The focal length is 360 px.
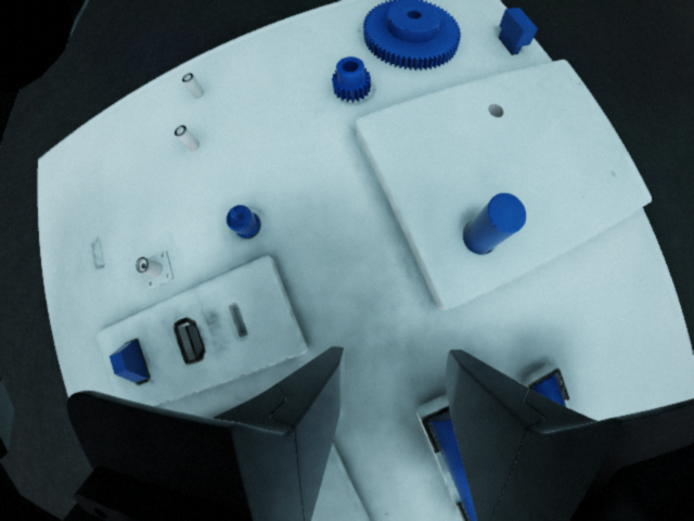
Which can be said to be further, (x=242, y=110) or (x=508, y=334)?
(x=242, y=110)

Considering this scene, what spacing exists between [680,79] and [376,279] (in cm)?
33.5

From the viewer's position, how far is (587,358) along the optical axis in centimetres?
15.7

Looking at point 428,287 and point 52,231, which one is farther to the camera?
point 52,231

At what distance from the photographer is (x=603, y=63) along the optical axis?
19.7cm

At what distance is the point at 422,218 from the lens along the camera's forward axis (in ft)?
0.533

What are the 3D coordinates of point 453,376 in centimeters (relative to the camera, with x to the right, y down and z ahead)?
(3.1, 3.3, 9.6)

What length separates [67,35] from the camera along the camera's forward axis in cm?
1.0

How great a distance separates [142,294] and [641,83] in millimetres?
387

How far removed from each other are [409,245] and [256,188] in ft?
0.282

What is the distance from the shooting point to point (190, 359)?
165 mm

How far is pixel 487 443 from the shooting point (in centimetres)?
6.9

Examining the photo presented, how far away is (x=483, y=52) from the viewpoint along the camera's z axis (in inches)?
7.65

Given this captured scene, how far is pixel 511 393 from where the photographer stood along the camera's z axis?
0.070 metres

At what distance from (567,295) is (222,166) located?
202 millimetres

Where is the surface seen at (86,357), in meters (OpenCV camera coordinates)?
(-0.161, 0.060, 0.174)
